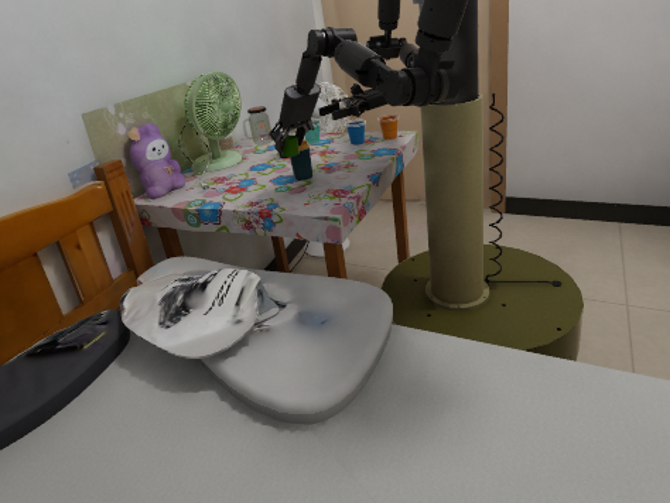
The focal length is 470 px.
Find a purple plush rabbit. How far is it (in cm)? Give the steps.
Location: (156, 156)
Edge pixels: (138, 127), (168, 191)
Size in the image = sqrt((168 - 138)**2 + (191 - 127)**2) = 71 px
Physical size ~ 22.0 cm
Distance from the camera = focal length * physical size / size in the image = 470 * 22.0 / 71 = 145.6 cm
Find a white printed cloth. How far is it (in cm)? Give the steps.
Location: (149, 308)
Edge pixels: (123, 322), (258, 308)
Size in the image = sqrt((258 - 123)**2 + (322 - 308)**2) = 136 px
Physical size ~ 31.6 cm
Distance from the camera = focal length * physical size / size in the image = 470 * 31.6 / 136 = 109.2 cm
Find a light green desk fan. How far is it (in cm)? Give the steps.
Location: (219, 113)
Edge pixels: (208, 73), (221, 169)
Size in the image = sqrt((221 - 208)**2 + (169 - 73)**2) = 97 px
Physical size ~ 32.9 cm
Distance from the camera = focal length * physical size / size in the image = 470 * 32.9 / 97 = 159.4 cm
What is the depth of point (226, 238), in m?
1.939
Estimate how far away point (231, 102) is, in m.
1.560
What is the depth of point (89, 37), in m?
1.320
